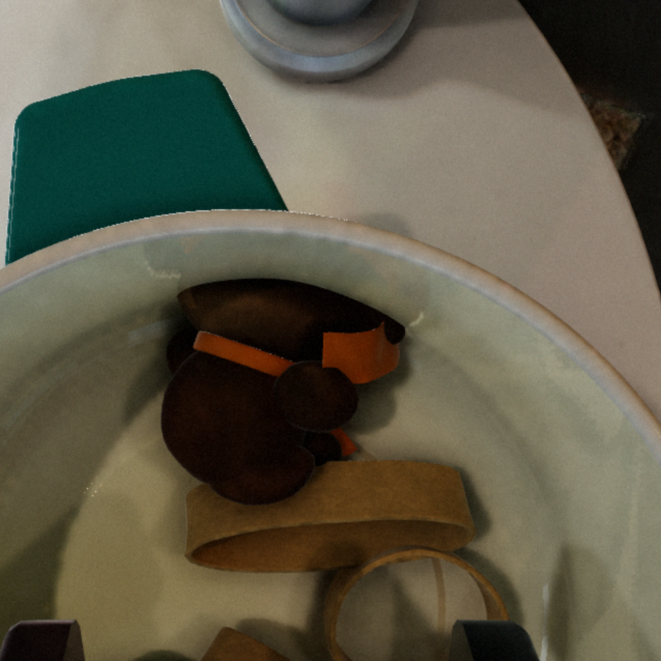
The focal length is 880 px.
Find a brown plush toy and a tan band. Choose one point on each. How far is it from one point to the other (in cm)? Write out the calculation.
Brown plush toy: at (233, 417), depth ≈ 14.0 cm
Tan band: at (235, 540), depth ≈ 15.8 cm
Gap in the image plane ≈ 2.2 cm
Depth gap = 15.8 − 14.0 = 1.8 cm
Distance = √(gap in the image plane² + depth gap²) = √(2.2² + 1.8²) = 2.8 cm
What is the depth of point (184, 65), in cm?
18.9
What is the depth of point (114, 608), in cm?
16.4
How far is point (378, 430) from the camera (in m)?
0.163
